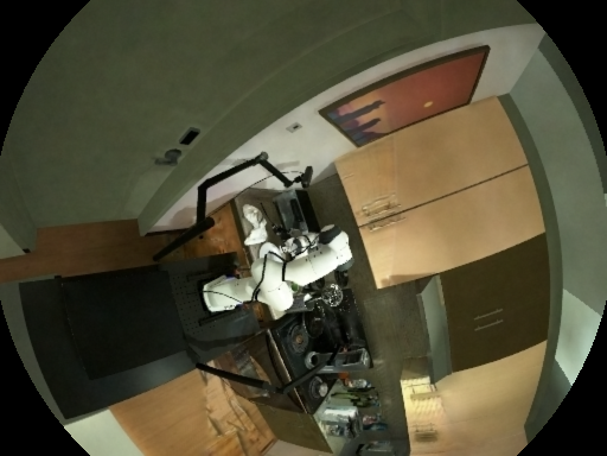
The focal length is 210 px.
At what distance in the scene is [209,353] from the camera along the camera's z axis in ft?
2.88

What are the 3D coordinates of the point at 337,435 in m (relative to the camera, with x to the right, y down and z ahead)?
(0.263, 1.607, 1.103)

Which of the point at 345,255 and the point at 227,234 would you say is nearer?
the point at 345,255

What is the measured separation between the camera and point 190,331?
0.84 meters

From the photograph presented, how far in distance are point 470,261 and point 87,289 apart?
1780mm

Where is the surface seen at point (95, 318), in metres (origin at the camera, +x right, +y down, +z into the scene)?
(-0.737, 0.321, 0.454)

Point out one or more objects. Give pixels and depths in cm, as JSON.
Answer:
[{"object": "white cloth", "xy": [251, 214], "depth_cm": 133.9}, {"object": "cabinet door", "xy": [491, 204], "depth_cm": 86.2}]

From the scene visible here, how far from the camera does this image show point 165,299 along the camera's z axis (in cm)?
73.3

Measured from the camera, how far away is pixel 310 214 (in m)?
1.62

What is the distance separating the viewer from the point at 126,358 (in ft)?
1.62

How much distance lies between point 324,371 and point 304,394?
218mm

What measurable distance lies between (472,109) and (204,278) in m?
1.75

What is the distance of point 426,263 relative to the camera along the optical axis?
1.09 meters

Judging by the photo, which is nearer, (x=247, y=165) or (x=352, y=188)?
(x=247, y=165)

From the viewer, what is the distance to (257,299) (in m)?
0.89

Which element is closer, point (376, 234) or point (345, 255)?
point (345, 255)

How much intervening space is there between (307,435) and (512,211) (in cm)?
234.9

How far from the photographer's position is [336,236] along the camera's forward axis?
89.2cm
